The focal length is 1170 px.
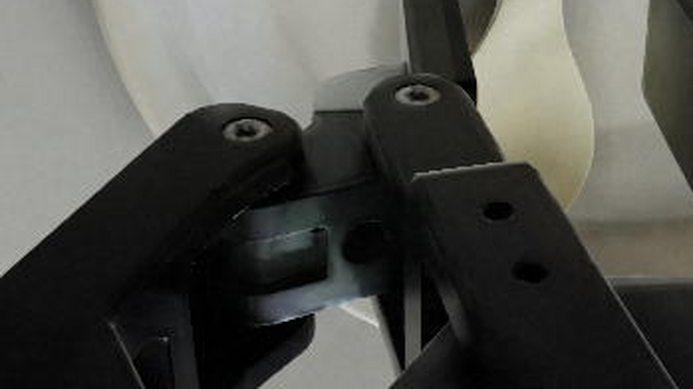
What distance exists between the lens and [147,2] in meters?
0.23

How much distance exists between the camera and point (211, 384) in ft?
0.40

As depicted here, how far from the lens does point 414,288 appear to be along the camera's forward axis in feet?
0.36

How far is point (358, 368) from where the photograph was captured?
0.977 feet

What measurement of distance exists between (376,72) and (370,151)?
0.064ft

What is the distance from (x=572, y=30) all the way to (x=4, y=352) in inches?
6.91

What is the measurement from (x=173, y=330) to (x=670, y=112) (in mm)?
83

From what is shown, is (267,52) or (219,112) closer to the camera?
(219,112)

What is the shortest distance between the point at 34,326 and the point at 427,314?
1.36 inches

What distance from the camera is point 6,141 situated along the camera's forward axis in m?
0.26

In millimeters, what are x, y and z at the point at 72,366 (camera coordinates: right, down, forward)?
(-21, 13, 91)

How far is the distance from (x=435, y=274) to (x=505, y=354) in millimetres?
16

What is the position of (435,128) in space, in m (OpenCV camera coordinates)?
(0.009, -0.007, 0.120)

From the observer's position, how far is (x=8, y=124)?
25.8 cm

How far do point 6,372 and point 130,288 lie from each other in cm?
1.3

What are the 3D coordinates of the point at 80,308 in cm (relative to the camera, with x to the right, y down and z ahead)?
(-2.2, 0.9, 9.7)

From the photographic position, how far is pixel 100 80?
0.25 metres

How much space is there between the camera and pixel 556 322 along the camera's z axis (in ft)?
0.28

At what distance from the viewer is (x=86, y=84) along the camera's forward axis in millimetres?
253
